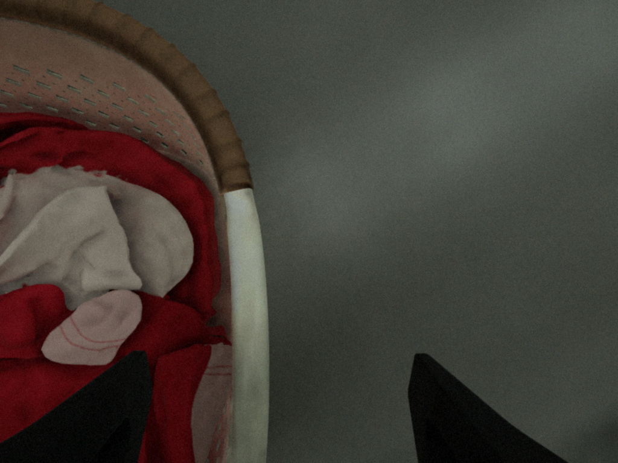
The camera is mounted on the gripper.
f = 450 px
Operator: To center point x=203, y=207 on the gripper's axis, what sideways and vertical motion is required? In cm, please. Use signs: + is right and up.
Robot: (-4.9, -2.5)
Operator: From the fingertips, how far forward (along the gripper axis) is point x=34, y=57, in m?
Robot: 0.093
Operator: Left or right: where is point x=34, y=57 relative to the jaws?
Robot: left
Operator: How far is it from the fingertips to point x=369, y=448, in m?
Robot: 0.216
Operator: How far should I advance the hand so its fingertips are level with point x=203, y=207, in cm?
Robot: 15.0
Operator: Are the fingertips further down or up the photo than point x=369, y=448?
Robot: up
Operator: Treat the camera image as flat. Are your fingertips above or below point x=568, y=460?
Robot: above
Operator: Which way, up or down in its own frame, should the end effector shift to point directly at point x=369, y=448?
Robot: down
